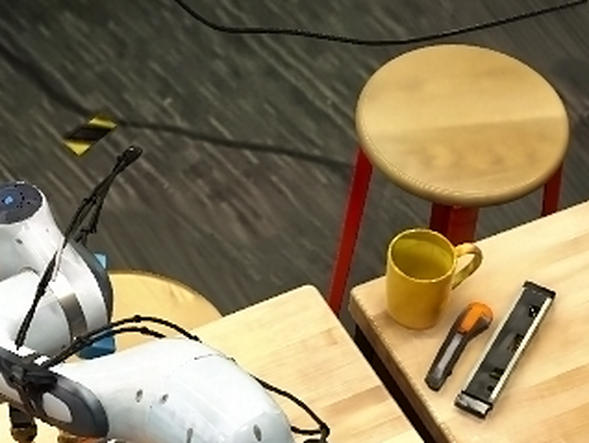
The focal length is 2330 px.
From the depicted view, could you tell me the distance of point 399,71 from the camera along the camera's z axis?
12.088 ft

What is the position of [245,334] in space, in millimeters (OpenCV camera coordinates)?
(-62, 142, 2923)

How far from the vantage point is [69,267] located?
2334 millimetres

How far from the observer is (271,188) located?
4.420 meters

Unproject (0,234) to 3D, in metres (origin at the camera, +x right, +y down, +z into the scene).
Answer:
(-0.291, 0.013, 2.335)

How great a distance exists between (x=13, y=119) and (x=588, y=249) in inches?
68.23

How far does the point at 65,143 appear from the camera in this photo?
14.622 ft

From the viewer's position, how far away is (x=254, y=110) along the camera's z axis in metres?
4.550

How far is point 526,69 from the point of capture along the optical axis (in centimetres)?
370.3

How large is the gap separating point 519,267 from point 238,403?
3.257 ft

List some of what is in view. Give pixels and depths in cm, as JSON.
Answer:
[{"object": "yellow mug", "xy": [423, 290], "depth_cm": 287.3}]

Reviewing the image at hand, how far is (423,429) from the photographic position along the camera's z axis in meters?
2.931

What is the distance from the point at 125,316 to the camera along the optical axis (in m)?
3.331
